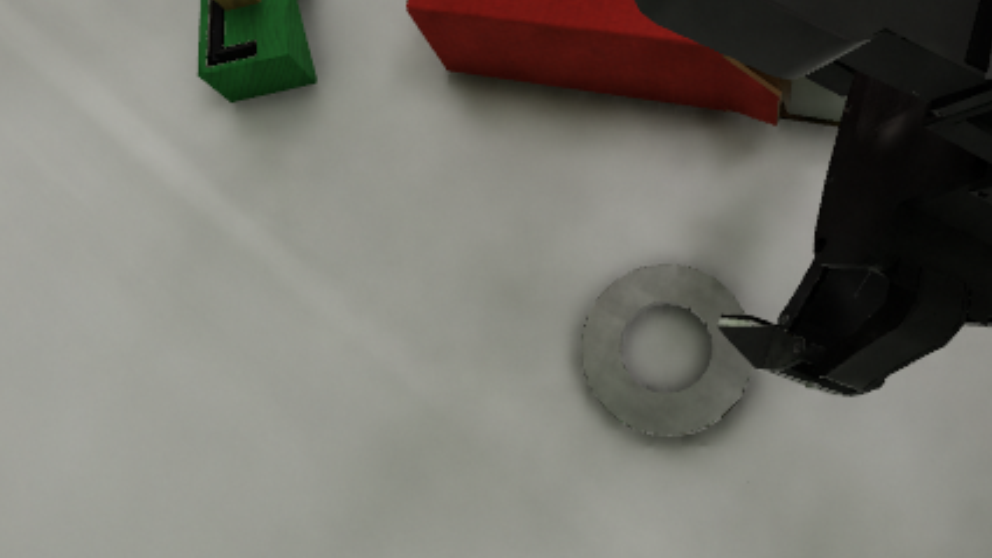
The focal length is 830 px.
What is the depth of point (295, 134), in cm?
49.1
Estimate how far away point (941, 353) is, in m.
0.380
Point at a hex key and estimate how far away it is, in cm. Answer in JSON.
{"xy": [215, 57], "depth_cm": 47.6}
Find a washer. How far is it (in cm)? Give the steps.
Position in the image: (668, 409)
Endpoints: (666, 264), (666, 436)
Span in the image = 436 − 264 = 172 px
Real span ≈ 8.2 cm
Depth = focal length × real span / span in the image = 830 × 8.2 / 172 = 39.6 cm
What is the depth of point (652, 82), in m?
0.430
